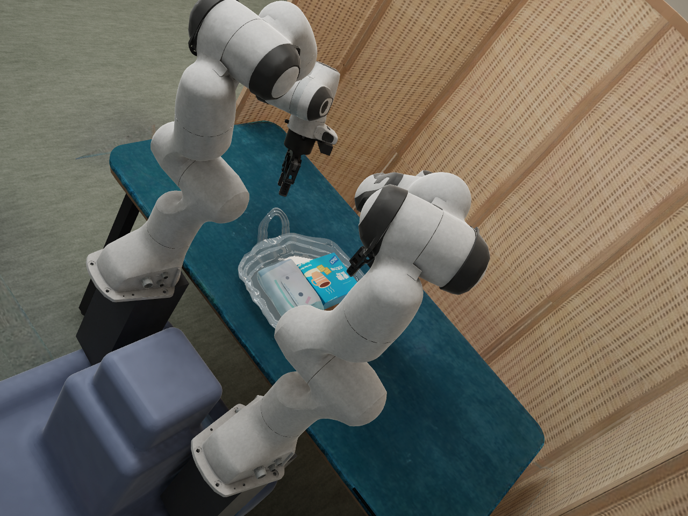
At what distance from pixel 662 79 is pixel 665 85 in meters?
0.021

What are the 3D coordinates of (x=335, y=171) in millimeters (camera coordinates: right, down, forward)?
(-36, -377, 2724)

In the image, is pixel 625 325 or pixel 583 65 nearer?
pixel 625 325

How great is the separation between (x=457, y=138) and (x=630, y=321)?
99.9 centimetres

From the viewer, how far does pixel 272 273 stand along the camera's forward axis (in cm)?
164.9

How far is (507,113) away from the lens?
94.18 inches

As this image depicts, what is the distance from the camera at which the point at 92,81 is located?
3.021 m

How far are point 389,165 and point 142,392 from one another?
1764 mm

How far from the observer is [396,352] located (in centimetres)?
179.0

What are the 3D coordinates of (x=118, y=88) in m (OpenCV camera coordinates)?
(-1.111, -0.833, 3.088)

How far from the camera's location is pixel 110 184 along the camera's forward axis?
2.662 metres

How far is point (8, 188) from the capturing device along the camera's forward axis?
7.831 feet

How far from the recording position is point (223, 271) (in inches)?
64.97

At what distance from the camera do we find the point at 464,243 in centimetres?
96.0

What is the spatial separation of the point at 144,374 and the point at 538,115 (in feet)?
5.542

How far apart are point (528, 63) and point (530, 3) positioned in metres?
0.206

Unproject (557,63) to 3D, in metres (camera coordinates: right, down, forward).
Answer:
(0.759, -0.692, 2.231)

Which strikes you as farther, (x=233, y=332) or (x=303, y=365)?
(x=233, y=332)

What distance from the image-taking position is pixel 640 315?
1956 millimetres

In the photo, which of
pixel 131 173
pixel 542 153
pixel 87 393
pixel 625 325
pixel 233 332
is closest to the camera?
pixel 87 393

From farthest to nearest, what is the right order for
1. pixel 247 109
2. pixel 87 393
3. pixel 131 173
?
pixel 247 109
pixel 131 173
pixel 87 393

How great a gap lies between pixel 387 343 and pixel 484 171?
1.637 m

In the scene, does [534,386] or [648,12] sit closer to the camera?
[648,12]
